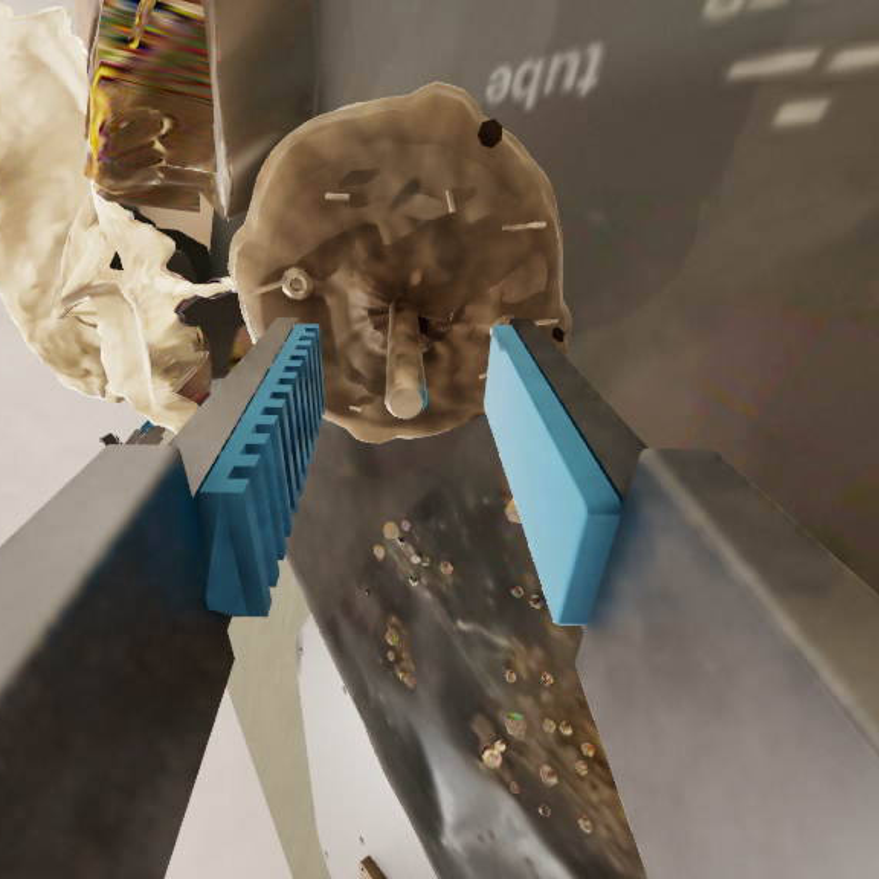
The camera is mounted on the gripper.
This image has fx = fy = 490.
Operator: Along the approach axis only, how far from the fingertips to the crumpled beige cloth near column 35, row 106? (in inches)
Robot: 11.8
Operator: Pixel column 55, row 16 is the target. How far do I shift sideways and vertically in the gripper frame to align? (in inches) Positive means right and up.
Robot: -8.3, 4.0
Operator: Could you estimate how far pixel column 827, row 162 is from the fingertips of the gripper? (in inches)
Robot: 3.8
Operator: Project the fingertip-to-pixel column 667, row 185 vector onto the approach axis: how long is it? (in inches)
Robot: 2.3
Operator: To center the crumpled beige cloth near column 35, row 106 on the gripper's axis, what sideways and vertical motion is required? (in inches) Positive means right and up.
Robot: -9.4, 2.2
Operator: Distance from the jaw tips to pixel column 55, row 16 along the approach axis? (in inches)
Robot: 12.0
